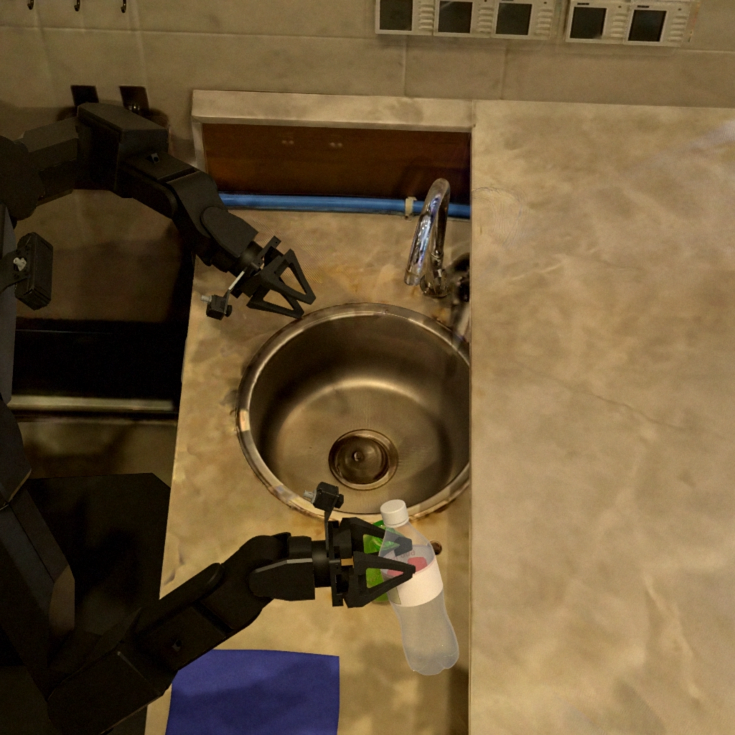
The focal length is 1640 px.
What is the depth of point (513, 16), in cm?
239.5
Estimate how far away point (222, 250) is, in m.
2.304
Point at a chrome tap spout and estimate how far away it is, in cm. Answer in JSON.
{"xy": [433, 209], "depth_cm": 231.9}
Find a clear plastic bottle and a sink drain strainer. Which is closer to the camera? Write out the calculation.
Clear plastic bottle: pixel (436, 652), depth ≈ 199.9 cm
Sink drain strainer: pixel (354, 455), depth ≈ 264.7 cm
Depths: 199.9 < 264.7
Closer to the camera: clear plastic bottle
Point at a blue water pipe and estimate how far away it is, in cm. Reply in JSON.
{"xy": [290, 202], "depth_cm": 271.1}
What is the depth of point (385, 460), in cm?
266.0
